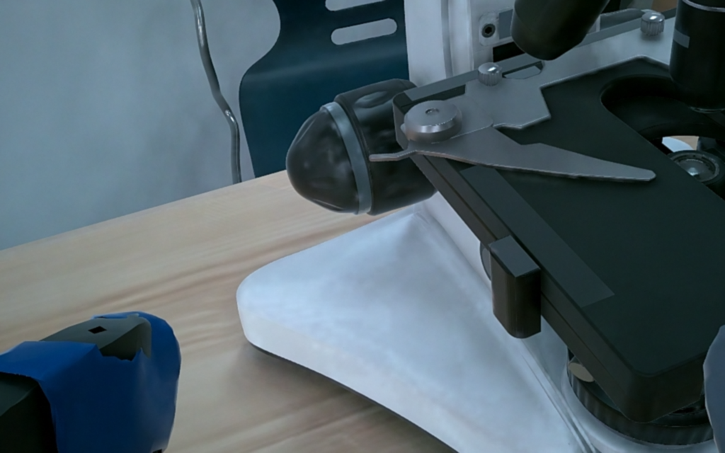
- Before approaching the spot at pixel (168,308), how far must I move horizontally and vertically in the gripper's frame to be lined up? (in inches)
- left 5.1 in, down 8.1 in
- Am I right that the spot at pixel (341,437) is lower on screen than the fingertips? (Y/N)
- Y
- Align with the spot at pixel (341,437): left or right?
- left
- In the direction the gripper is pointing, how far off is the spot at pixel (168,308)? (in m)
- roughly 0.293 m
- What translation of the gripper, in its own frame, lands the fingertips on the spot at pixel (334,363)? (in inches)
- left 1.2 in, down 7.1 in, forward 8.4 in
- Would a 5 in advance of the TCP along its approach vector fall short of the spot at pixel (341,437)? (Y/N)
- Y
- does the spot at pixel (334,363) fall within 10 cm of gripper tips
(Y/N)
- N
